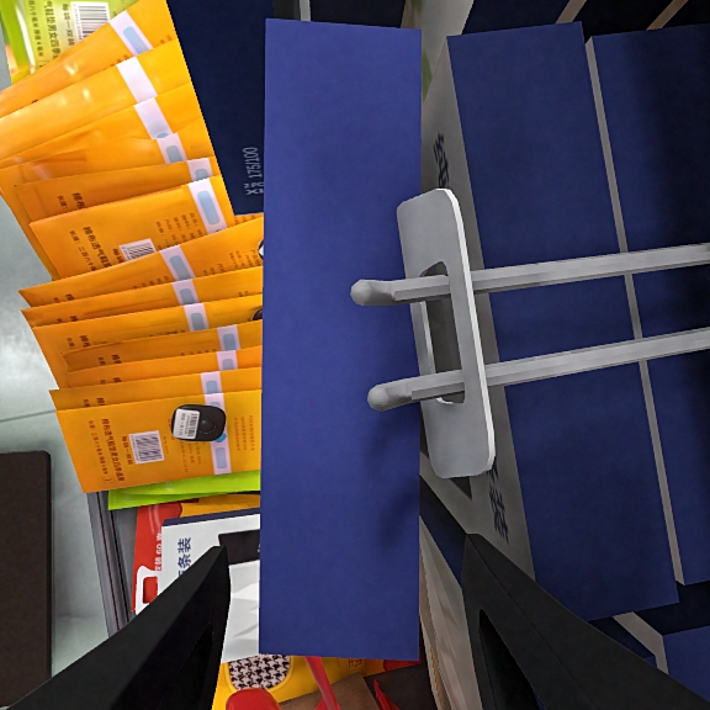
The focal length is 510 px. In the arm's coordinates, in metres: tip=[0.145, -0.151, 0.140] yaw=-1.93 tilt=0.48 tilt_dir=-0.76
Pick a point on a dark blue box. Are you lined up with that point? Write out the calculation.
Dark blue box: at (313, 114)
Spot straight below the gripper: (303, 489)
Gap right in the picture ≈ -0.010 m
Gap up in the picture ≈ 0.094 m
Picture right, in the arm's axes = (cos(yaw), sin(yaw)) = (cos(-1.93), sin(-1.93)) = (-0.352, -0.936)
Picture up, in the arm's axes = (-sin(yaw), cos(yaw)) = (0.936, -0.352)
Move = gap right × picture right + gap up × picture up = -0.010 × (-0.352, -0.936) + 0.094 × (0.936, -0.352) = (0.092, -0.024) m
New position = tip + move = (0.145, -0.151) + (0.092, -0.024) = (0.237, -0.175) m
Length of the move = √(0.092² + (-0.024)²) = 0.095 m
Lined up (within 0.02 m)? 0.095 ≥ 0.02, so no
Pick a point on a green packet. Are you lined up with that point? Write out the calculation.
Green packet: at (228, 478)
Spot straight below the gripper: (303, 489)
Gap right in the picture ≈ -0.035 m
Gap up in the picture ≈ -0.059 m (as if seen from straight overhead; perspective puts the point's pixel above the landing spot)
Picture right, in the arm's axes = (cos(yaw), sin(yaw)) = (cos(-1.93), sin(-1.93)) = (-0.352, -0.936)
Picture up, in the arm's axes = (-sin(yaw), cos(yaw)) = (0.936, -0.352)
Move = gap right × picture right + gap up × picture up = -0.035 × (-0.352, -0.936) + (-0.059) × (0.936, -0.352) = (-0.043, 0.054) m
New position = tip + move = (0.145, -0.151) + (-0.043, 0.054) = (0.102, -0.097) m
Length of the move = √((-0.043)² + 0.054²) = 0.069 m
Lined up (within 0.02 m)? 0.069 ≥ 0.02, so no
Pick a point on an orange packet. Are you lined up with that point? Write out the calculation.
Orange packet: at (233, 356)
Spot straight below the gripper: (303, 489)
Gap right in the picture ≈ -0.030 m
Gap up in the picture ≈ 0.063 m
Picture right, in the arm's axes = (cos(yaw), sin(yaw)) = (cos(-1.93), sin(-1.93)) = (-0.352, -0.936)
Picture up, in the arm's axes = (-sin(yaw), cos(yaw)) = (0.936, -0.352)
Move = gap right × picture right + gap up × picture up = -0.030 × (-0.352, -0.936) + 0.063 × (0.936, -0.352) = (0.070, 0.006) m
New position = tip + move = (0.145, -0.151) + (0.070, 0.006) = (0.215, -0.145) m
Length of the move = √(0.070² + 0.006²) = 0.070 m
Lined up (within 0.02 m)? 0.070 ≥ 0.02, so no
